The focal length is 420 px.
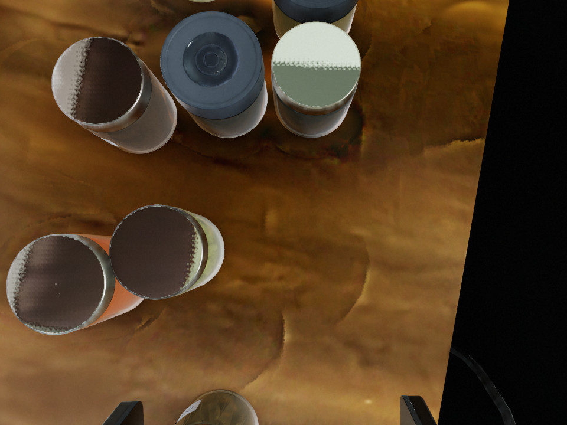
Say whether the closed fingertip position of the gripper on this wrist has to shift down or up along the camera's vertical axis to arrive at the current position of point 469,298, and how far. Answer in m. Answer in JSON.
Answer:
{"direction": "down", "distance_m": 0.148}

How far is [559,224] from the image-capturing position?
3.505 ft

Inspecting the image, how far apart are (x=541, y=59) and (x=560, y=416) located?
3.000 feet

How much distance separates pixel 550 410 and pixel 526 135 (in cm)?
69.4

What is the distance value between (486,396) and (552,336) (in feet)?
0.73

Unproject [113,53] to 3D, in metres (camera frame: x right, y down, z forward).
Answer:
(-0.131, -0.122, 0.328)

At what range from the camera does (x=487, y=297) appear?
3.498 ft

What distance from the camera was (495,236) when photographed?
1.08m

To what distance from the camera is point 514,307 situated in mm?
1058

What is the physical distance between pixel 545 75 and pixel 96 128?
3.882 feet

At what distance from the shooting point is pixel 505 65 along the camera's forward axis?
112.0 cm

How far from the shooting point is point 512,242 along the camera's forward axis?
42.27 inches

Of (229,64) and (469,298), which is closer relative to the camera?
(229,64)

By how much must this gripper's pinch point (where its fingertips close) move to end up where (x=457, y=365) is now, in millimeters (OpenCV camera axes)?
(442, 314, 899)

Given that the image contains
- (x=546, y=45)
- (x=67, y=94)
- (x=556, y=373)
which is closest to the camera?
(x=67, y=94)

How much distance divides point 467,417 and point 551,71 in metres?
0.92

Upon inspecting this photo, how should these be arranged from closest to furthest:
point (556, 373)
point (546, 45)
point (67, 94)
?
point (67, 94) → point (556, 373) → point (546, 45)

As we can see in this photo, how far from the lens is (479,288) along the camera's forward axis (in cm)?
107.0

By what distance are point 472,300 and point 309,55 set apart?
0.94 m

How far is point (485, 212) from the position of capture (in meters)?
1.09

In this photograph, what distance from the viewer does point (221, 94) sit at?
1.079 ft

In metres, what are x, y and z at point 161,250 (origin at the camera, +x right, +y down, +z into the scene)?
(-0.090, 0.028, 0.313)

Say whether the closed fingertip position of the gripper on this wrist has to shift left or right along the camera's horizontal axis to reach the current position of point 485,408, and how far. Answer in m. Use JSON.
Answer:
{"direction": "right", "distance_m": 0.506}

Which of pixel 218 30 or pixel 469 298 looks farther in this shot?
pixel 469 298

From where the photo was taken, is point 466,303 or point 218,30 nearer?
point 218,30

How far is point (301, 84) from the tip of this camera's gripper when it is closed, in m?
0.24

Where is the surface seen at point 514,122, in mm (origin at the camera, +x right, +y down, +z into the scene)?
(609, -238, 1103)
